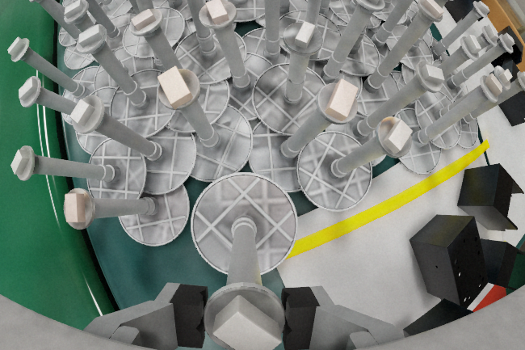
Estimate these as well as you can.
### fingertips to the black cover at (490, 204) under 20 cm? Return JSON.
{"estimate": false}

